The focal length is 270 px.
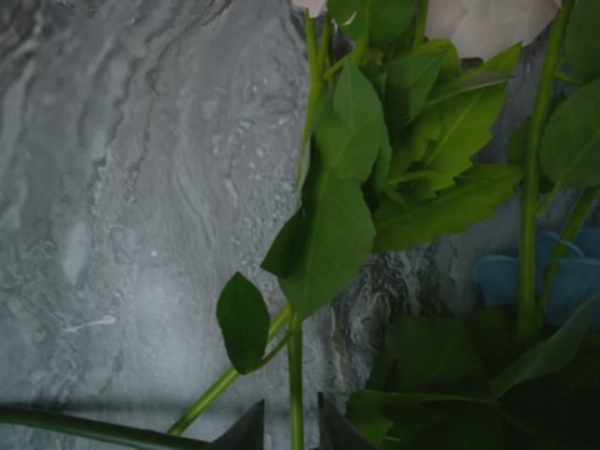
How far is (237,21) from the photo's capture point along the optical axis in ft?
0.46

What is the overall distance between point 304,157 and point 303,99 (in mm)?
61

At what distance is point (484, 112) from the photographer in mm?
84

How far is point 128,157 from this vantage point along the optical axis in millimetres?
143

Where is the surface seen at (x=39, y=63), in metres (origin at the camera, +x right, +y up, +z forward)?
(-0.136, 0.084, 0.142)

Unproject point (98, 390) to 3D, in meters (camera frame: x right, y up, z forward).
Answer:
(-0.108, -0.089, 0.147)

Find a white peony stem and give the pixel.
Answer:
(331, 238)

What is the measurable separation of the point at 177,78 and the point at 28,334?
0.16 m

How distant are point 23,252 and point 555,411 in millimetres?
246

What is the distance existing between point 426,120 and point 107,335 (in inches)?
7.22

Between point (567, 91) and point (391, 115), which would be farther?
point (567, 91)

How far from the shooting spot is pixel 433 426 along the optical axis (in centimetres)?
10.7

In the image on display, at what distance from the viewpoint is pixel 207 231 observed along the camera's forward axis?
143 mm

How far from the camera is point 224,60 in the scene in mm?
140

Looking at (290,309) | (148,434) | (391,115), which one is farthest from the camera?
(148,434)

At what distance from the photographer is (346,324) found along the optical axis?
0.14 m

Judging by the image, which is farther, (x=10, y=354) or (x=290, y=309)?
(x=10, y=354)

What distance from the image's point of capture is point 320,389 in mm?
145
